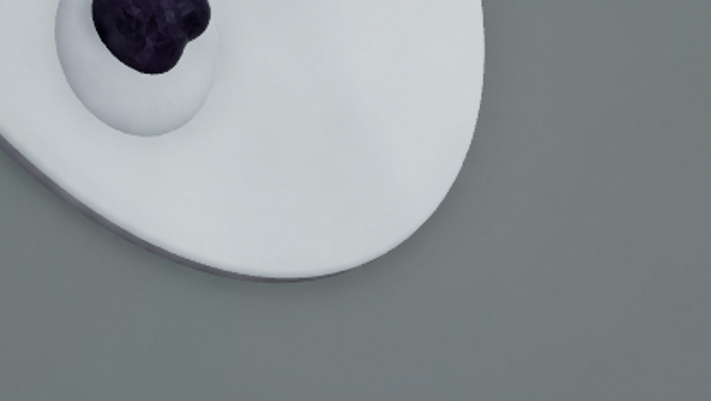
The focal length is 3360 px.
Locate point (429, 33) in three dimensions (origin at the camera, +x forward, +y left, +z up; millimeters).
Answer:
(429, -9, 21)

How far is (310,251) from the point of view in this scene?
15.57 inches

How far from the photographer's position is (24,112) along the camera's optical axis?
0.37 metres

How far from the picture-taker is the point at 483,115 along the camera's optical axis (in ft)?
1.43

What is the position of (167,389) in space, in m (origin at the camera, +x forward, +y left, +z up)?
(0.372, 0.021, -0.021)

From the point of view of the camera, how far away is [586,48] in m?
0.46

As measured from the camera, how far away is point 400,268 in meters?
0.41

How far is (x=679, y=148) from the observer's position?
1.519 ft

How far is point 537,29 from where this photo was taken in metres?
0.45

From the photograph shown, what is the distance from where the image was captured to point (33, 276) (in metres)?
0.36

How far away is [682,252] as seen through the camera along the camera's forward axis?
17.82 inches

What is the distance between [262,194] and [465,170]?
42 mm

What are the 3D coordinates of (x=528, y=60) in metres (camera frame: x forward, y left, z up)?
(0.447, -0.023, 0.019)
